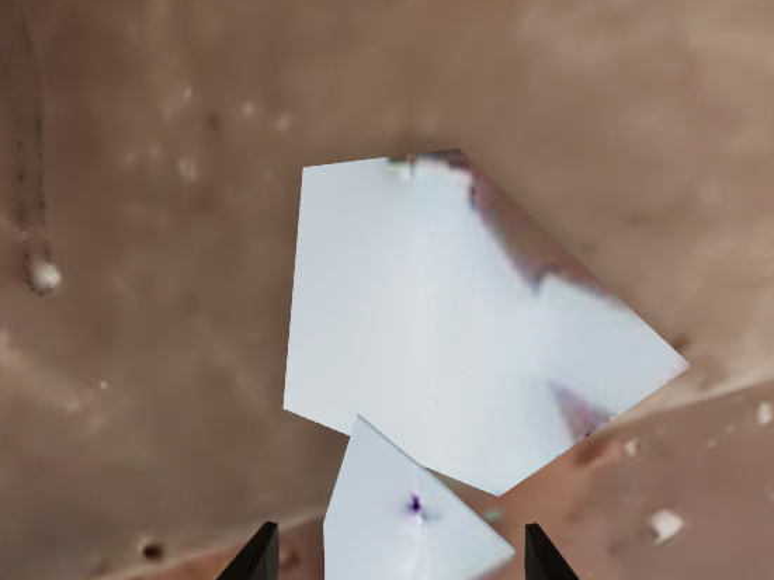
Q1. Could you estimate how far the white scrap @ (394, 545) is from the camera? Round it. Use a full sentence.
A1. The depth of the white scrap @ (394, 545) is 16 centimeters.

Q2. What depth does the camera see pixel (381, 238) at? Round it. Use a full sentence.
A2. From the viewpoint of this photo, pixel (381, 238) is 15 centimeters away.

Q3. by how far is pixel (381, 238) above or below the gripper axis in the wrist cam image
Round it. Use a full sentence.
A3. Seen from the wrist camera, pixel (381, 238) sits off the gripper axis vertically, at 8 centimeters up.

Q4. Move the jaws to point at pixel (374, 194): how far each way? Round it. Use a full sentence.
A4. In its own frame, the gripper should go toward pixel (374, 194) by 1 centimeter to the left and 9 centimeters up.

